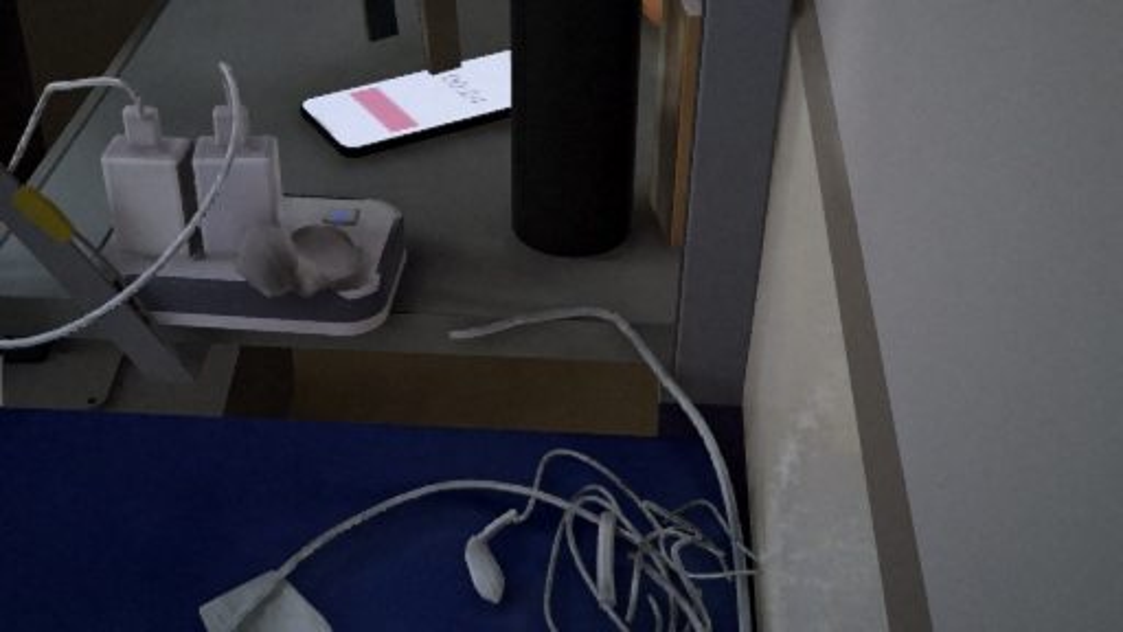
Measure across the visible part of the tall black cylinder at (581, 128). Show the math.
Physical size ≈ 6.4 cm
Opposite edges: (511, 128), (635, 128)
Size in pixels = 635 − 511 = 124 px
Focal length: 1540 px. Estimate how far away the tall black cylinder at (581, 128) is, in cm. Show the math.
Depth = focal length × physical size / size in pixels = 1540 × 6.4 / 124 = 79.5 cm
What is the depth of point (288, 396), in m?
1.78
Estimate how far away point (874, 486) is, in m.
0.39
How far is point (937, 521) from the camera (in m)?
0.34
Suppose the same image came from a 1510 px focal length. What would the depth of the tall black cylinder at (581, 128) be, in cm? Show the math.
Depth = focal length × physical size / size in pixels = 1510 × 6.4 / 124 = 77.9 cm
